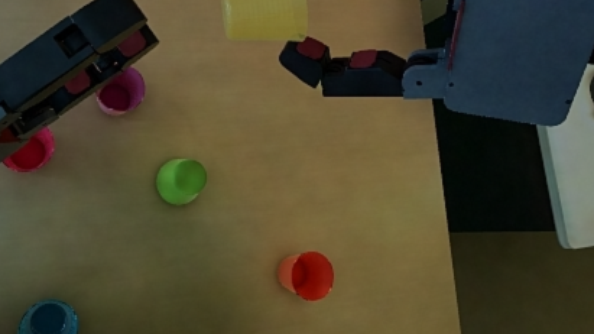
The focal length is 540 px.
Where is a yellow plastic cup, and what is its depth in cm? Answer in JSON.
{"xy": [259, 13], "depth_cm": 55.6}
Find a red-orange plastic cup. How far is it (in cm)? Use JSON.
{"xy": [302, 275], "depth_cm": 94.7}
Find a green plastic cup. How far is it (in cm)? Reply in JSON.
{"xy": [175, 180], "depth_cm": 82.8}
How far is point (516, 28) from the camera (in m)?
0.489
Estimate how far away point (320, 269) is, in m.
0.911
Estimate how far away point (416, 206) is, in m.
1.059
